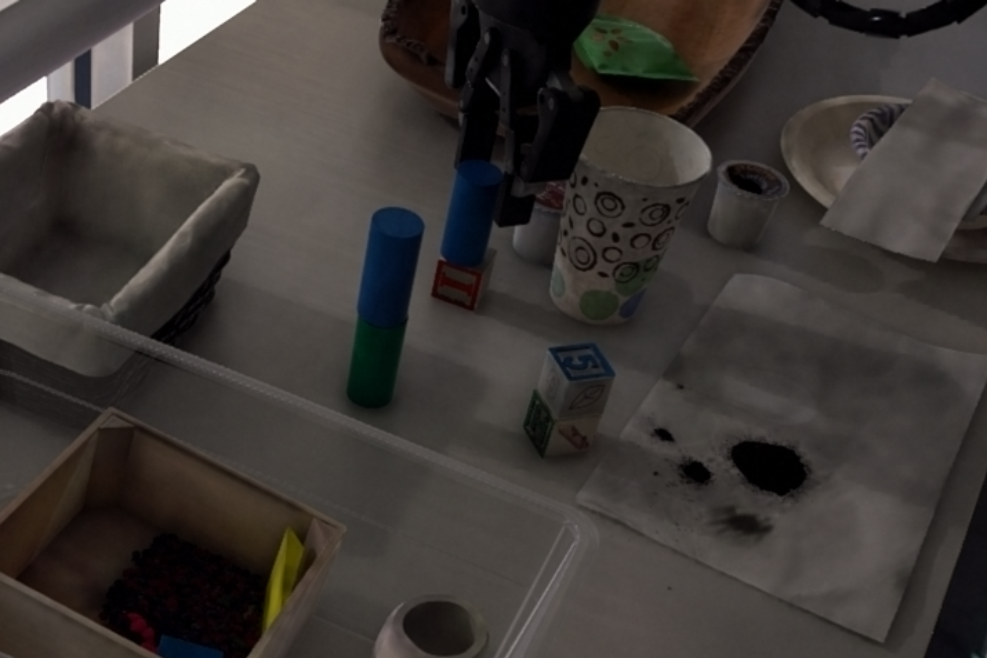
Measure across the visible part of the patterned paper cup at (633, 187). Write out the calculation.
Physical size ≈ 13.5 cm
Edges: (573, 317), (666, 116)
Apparent size = √((666 − 573)² + (317 − 116)²) = 221 px
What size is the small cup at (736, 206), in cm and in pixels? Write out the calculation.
Physical size ≈ 6.0 cm
Edges: (717, 239), (762, 164)
Apparent size = √((762 − 717)² + (239 − 164)²) = 87 px
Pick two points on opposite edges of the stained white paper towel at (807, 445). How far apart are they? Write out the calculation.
Physical size ≈ 17.7 cm
Edges: (657, 383), (938, 499)
Apparent size = √((938 − 657)² + (499 − 383)²) = 304 px
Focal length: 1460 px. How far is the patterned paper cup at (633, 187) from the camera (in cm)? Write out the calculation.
Distance = focal length × physical size ÷ apparent size = 1460 × 13.5 ÷ 221 = 89.2 cm
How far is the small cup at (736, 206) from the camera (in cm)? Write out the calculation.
Distance = focal length × physical size ÷ apparent size = 1460 × 6.0 ÷ 87 = 100.7 cm
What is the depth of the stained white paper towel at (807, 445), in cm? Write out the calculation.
Distance = focal length × physical size ÷ apparent size = 1460 × 17.7 ÷ 304 = 85.0 cm
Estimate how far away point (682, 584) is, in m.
0.79
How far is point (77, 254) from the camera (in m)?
0.91
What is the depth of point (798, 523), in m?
0.83
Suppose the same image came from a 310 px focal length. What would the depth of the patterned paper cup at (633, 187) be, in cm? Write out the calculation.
Distance = focal length × physical size ÷ apparent size = 310 × 13.5 ÷ 221 = 18.9 cm
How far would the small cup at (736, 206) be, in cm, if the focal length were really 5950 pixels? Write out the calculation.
Distance = focal length × physical size ÷ apparent size = 5950 × 6.0 ÷ 87 = 410.3 cm
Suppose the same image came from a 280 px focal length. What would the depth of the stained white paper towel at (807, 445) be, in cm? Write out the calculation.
Distance = focal length × physical size ÷ apparent size = 280 × 17.7 ÷ 304 = 16.3 cm
